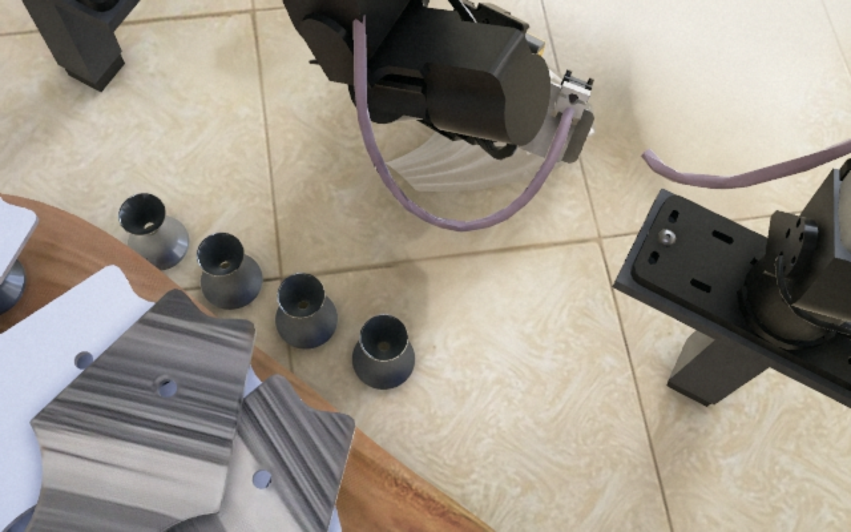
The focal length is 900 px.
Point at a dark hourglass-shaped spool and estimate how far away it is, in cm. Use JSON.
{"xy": [375, 375], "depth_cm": 75.0}
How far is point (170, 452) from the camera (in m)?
0.488
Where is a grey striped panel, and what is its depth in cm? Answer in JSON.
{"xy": [115, 444], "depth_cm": 48.9}
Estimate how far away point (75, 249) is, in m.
0.677
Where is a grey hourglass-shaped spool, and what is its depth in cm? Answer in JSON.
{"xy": [148, 208], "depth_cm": 75.3}
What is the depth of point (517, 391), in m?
0.762
